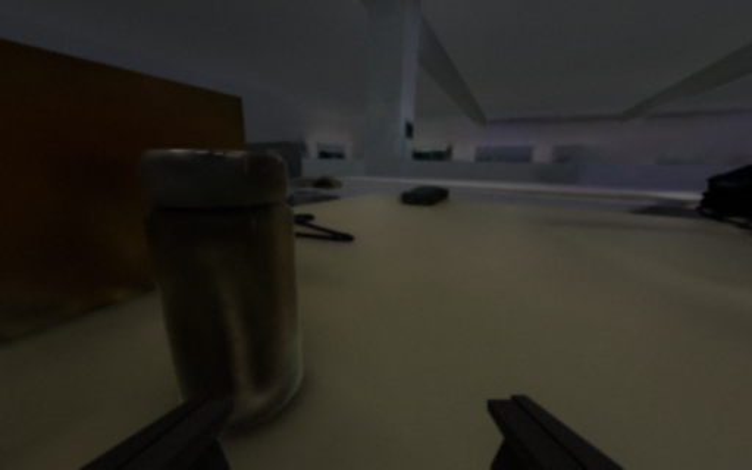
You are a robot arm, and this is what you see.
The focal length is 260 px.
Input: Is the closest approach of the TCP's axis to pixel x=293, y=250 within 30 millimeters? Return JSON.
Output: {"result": false}
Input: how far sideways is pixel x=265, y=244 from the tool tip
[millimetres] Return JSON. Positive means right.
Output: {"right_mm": -52}
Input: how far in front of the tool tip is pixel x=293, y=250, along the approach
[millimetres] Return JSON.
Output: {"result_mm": 62}
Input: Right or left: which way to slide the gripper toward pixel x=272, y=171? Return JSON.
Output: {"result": "left"}
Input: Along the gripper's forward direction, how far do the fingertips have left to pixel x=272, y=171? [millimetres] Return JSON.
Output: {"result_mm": 34}
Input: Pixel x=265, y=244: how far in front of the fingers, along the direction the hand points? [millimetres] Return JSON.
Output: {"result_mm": 38}
